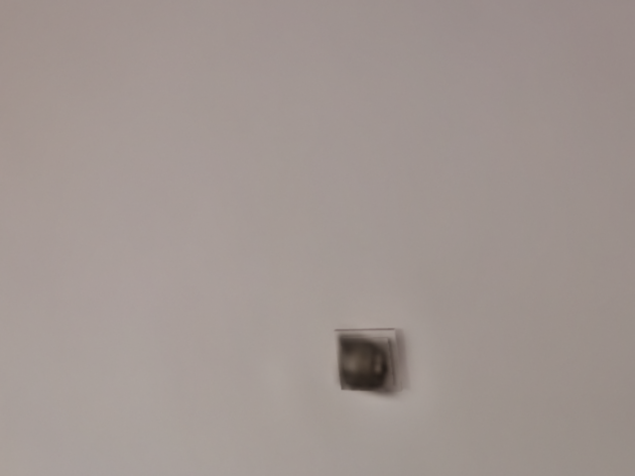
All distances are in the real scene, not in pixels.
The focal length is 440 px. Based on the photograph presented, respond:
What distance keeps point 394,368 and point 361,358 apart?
0.152ft

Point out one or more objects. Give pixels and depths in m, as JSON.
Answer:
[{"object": "dark square wall fixture", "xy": [377, 369], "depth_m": 0.601}]

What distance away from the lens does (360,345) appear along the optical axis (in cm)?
60.6

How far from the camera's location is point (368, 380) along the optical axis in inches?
23.90

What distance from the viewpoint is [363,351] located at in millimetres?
606

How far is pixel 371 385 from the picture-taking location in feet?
1.999

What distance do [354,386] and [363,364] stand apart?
3.7 centimetres

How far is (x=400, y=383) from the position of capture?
1.954 ft

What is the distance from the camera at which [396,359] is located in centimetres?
59.5

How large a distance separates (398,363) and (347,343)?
0.074 meters

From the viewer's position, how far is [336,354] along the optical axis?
0.622m

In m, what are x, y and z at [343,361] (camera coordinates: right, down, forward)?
(0.037, 0.174, 0.617)

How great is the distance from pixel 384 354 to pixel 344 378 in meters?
0.071

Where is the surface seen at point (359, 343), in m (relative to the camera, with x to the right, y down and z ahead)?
(0.059, 0.147, 0.607)

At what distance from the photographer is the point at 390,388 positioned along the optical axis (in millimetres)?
601
